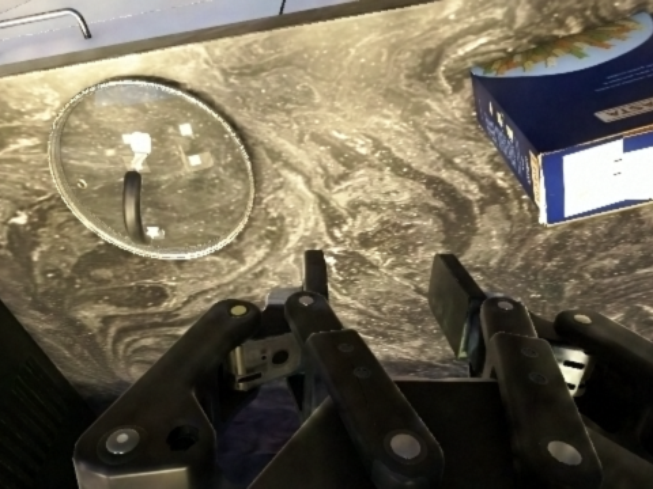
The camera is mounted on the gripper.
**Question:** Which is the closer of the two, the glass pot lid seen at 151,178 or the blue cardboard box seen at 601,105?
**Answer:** the blue cardboard box

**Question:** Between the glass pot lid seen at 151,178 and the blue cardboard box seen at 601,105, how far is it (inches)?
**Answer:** ~11.6 in

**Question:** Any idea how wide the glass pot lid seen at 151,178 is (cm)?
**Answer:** ~16.4 cm

